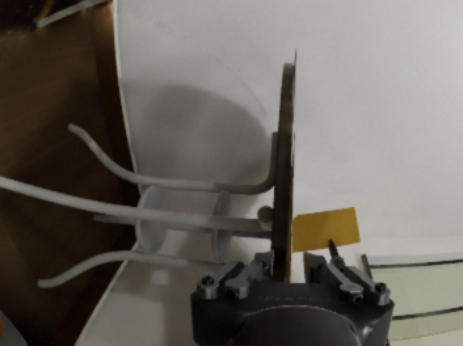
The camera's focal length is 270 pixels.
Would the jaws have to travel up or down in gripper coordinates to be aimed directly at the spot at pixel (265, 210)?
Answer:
up
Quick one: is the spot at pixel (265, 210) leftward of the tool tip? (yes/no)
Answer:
yes
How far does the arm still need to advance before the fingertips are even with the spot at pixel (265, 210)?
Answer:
17.8 cm
